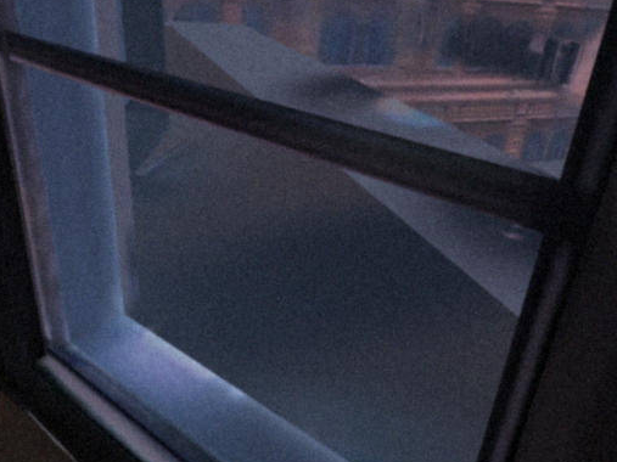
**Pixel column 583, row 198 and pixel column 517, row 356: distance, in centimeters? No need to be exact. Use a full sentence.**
The 3D distance between pixel column 583, row 198 and pixel column 517, row 356 comes to 5 centimetres.

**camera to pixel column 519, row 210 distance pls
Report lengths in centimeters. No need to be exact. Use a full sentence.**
The distance from the camera to pixel column 519, row 210 is 15 centimetres.

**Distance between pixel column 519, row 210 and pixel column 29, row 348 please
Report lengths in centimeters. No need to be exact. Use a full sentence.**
The segment joining pixel column 519, row 210 and pixel column 29, row 348 has a length of 36 centimetres.

